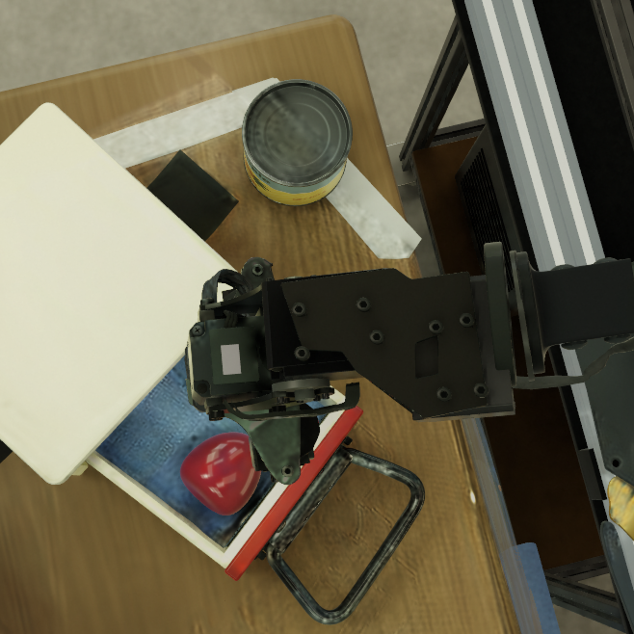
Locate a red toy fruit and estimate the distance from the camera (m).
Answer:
(219, 487), 0.666 m

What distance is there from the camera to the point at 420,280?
0.413 metres

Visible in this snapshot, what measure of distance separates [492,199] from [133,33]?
1.814ft

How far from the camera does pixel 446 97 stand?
1126mm

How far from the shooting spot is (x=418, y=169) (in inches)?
50.63

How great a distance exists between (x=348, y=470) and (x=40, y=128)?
270mm

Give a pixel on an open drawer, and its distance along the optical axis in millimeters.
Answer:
(322, 473), 695 millimeters

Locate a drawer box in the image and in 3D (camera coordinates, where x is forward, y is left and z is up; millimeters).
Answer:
(65, 293), at (652, 134, 13)

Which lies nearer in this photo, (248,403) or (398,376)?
(398,376)

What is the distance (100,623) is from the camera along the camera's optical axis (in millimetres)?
727

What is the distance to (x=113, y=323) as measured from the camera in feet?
2.135

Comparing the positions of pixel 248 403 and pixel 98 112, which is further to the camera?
pixel 98 112

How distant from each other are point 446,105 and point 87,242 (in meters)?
0.573

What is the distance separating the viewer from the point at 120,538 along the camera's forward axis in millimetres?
735

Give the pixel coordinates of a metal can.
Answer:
(312,148)

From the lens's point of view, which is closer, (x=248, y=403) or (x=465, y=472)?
(x=248, y=403)

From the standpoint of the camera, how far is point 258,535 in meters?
0.653

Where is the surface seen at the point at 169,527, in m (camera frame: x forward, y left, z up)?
(0.737, 0.089, -0.126)

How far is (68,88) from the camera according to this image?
77.1 centimetres

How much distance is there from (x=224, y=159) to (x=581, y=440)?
11.49 inches

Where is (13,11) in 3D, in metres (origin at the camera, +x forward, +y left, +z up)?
(1.463, 0.361, 0.364)
